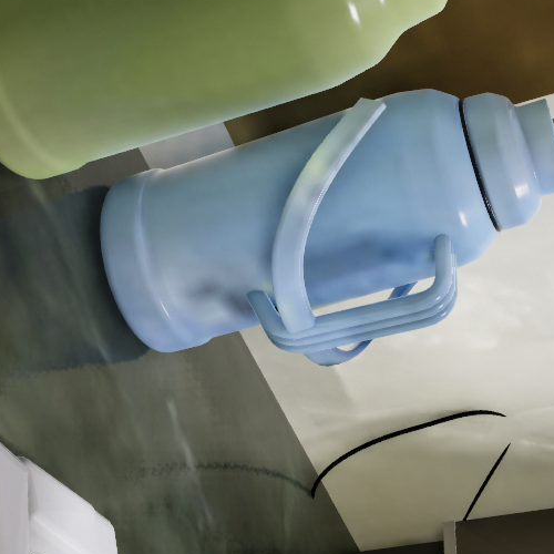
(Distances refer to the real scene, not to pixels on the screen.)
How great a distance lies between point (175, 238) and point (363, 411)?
18.44 inches

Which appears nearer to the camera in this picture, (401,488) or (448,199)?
(448,199)

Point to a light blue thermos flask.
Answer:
[416,187]

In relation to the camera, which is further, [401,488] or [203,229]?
[401,488]

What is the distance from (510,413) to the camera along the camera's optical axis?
113.6 cm

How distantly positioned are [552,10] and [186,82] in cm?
36.1

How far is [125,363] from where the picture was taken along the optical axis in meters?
0.810

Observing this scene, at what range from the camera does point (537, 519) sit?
1.235 meters

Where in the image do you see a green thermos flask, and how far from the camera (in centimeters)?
(65, 50), 62.1 centimeters

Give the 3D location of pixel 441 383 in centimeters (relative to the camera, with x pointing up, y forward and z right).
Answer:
(-12.4, 111.4, 19.1)

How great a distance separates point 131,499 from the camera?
769 mm

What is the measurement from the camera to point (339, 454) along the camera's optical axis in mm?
1211

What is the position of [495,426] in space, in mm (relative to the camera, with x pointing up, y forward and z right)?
(-178, 1152, 261)

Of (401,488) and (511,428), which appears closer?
(511,428)

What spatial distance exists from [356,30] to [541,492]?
0.814m

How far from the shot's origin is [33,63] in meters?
0.630

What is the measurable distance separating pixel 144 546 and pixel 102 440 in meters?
0.098

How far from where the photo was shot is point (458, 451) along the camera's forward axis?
1187 mm

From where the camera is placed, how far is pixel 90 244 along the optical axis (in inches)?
31.37
